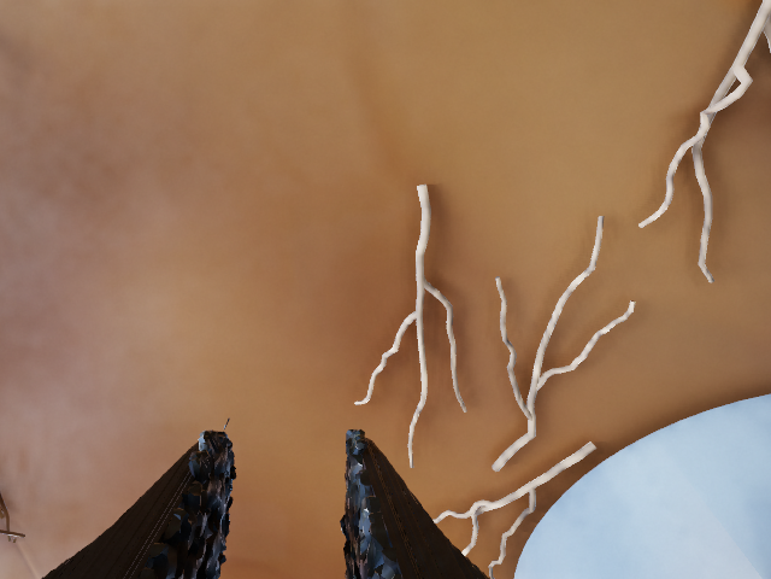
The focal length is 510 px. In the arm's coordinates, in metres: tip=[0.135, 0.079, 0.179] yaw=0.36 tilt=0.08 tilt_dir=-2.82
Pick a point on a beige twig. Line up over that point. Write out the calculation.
Beige twig: at (533, 392)
Where the gripper would land: (325, 239)
Error right in the picture ≈ 0.093 m
Error up in the picture ≈ -0.063 m
Picture right, in the arm's axes = (cos(yaw), sin(yaw)) = (cos(0.36), sin(0.36)) = (0.936, 0.352)
Picture up, in the arm's axes = (-sin(yaw), cos(yaw)) = (-0.352, 0.936)
Move = error right × picture right + error up × picture up = 0.093 × (0.936, 0.352) + (-0.063) × (-0.352, 0.936) = (0.109, -0.026) m
Goal = tip + move = (0.135, 0.079) + (0.109, -0.026) = (0.244, 0.053) m
Length of the move = √(0.109² + (-0.026)²) = 0.112 m
Already lined up (within 0.02 m)? 0.112 ≥ 0.02, so no
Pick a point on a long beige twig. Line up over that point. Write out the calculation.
Long beige twig: at (425, 237)
Where the gripper would land: (325, 239)
Error right in the picture ≈ 0.038 m
Error up in the picture ≈ 0.006 m
Picture right, in the arm's axes = (cos(yaw), sin(yaw)) = (cos(0.36), sin(0.36)) = (0.936, 0.352)
Picture up, in the arm's axes = (-sin(yaw), cos(yaw)) = (-0.352, 0.936)
Move = error right × picture right + error up × picture up = 0.038 × (0.936, 0.352) + 0.006 × (-0.352, 0.936) = (0.033, 0.019) m
Goal = tip + move = (0.135, 0.079) + (0.033, 0.019) = (0.168, 0.098) m
Length of the move = √(0.033² + 0.019²) = 0.038 m
Already lined up (within 0.02 m)? 0.038 ≥ 0.02, so no
